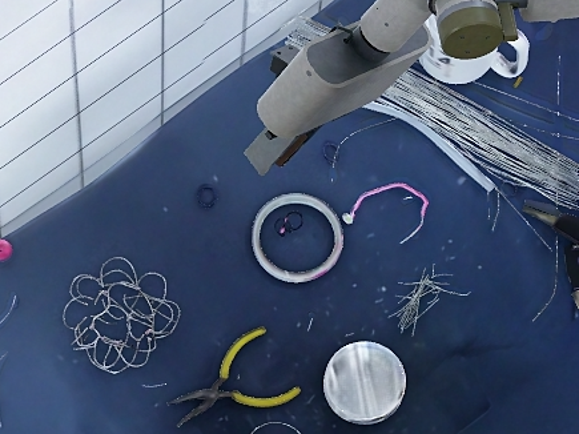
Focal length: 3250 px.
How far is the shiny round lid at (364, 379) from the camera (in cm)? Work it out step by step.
Real size ≈ 8.2 cm
Edges: (364, 340), (364, 424)
Size in pixels = 424 - 340 = 84 px
Distance from the camera = focal length × real size / size in pixels = 3250 × 8.2 / 84 = 317.3 cm
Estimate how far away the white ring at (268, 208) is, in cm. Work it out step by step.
Real size ≈ 9.1 cm
Edges: (251, 237), (343, 237)
Size in pixels = 343 - 251 = 92 px
Distance from the camera = focal length × real size / size in pixels = 3250 × 9.1 / 92 = 321.5 cm
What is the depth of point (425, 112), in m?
3.266
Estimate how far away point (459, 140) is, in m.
3.255
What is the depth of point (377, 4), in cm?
271.4
